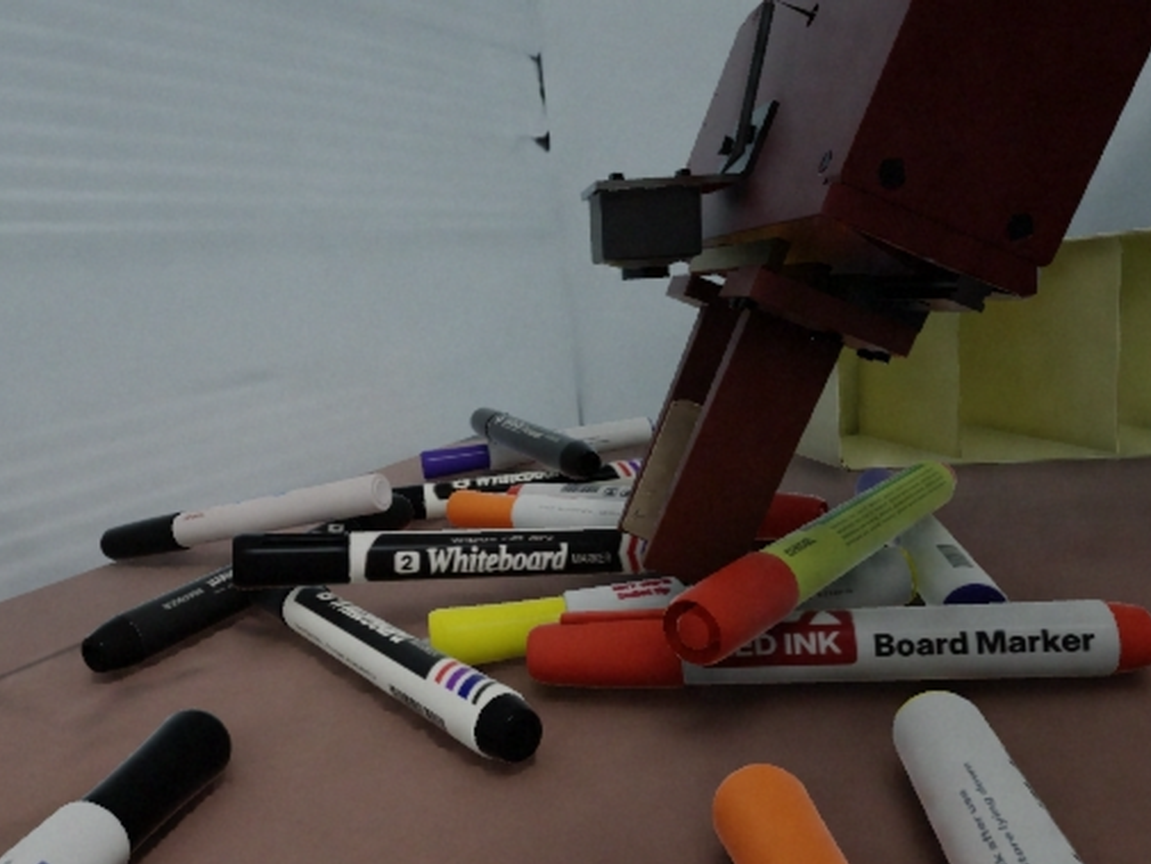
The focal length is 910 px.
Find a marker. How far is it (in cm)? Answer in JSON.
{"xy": [792, 650], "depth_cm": 20.3}
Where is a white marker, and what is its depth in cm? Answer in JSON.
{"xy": [988, 814], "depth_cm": 13.2}
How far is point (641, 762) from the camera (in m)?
0.187
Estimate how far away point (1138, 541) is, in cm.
27.7
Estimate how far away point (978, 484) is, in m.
0.359
